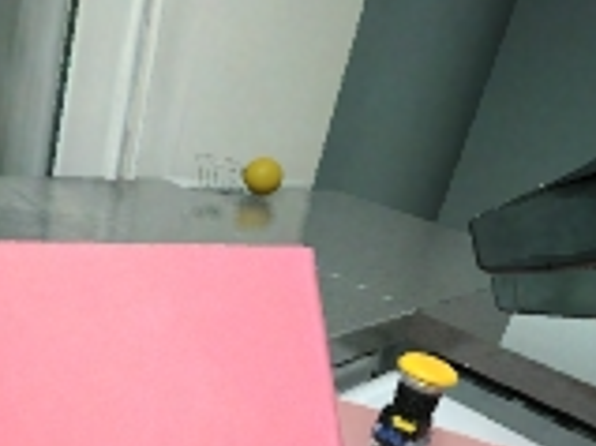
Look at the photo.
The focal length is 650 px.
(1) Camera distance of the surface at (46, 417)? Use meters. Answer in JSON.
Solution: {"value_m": 0.085}
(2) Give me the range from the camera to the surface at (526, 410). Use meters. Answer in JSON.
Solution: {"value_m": 0.800}
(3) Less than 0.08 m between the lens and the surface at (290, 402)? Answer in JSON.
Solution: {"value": false}
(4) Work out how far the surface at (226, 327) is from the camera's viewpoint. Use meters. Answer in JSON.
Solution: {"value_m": 0.102}
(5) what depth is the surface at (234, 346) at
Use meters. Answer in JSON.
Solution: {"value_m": 0.102}
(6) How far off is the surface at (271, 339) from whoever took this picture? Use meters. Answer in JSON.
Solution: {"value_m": 0.105}
